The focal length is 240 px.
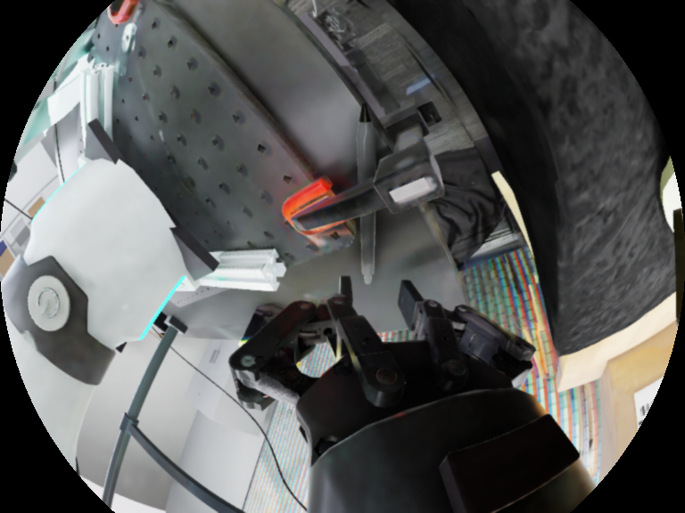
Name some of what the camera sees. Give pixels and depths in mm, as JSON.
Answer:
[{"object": "pen", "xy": [367, 150], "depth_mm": 116}]

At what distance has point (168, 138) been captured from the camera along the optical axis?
0.418 feet

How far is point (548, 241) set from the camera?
4.88 inches

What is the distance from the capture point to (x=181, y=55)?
81 millimetres

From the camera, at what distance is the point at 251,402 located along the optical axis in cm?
7.9

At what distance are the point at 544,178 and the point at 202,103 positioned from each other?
20.4 cm

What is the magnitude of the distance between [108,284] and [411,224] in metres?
0.216

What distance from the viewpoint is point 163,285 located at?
0.155m

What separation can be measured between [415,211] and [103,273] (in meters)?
0.215

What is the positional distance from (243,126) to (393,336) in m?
1.191

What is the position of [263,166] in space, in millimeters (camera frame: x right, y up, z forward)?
(-49, 56, 134)

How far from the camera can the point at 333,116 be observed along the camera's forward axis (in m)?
0.116

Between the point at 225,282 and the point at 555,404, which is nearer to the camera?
the point at 225,282

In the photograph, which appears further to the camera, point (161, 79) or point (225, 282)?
point (225, 282)

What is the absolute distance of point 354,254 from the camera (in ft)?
0.633

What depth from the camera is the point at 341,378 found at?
0.077m

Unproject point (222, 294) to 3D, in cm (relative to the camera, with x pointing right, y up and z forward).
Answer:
(-18.0, -5.7, 32.1)

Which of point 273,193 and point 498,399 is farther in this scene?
point 273,193
